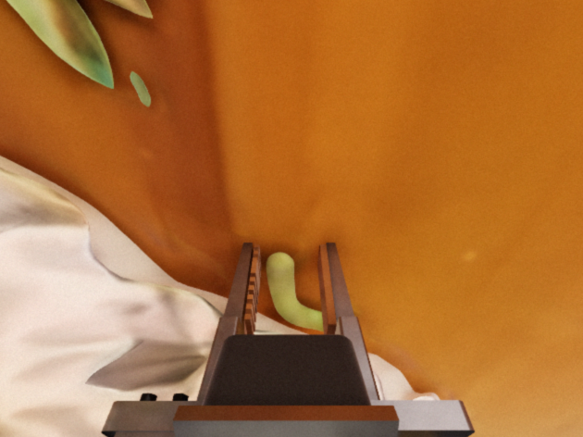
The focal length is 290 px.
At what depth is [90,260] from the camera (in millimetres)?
108

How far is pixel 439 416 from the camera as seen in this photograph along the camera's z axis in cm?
6.7

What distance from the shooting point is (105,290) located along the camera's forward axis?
0.373 feet

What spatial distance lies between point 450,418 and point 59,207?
0.137 metres

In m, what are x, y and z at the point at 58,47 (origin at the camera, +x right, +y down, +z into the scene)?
(-0.059, -0.043, 0.072)

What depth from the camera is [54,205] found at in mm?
104

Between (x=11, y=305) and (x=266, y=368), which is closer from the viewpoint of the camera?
(x=266, y=368)

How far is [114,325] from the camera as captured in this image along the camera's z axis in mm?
115

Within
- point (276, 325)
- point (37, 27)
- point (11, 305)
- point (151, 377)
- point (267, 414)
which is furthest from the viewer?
point (276, 325)

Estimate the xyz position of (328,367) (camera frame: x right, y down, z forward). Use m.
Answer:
(0.006, 0.023, 0.044)

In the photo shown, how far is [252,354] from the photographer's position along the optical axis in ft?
0.153

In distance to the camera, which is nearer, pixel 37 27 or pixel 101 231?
pixel 37 27

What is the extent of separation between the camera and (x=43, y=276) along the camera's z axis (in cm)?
10.2

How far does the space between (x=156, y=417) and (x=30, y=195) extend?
87 millimetres

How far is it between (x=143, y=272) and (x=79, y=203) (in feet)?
0.125

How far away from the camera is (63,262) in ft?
0.341
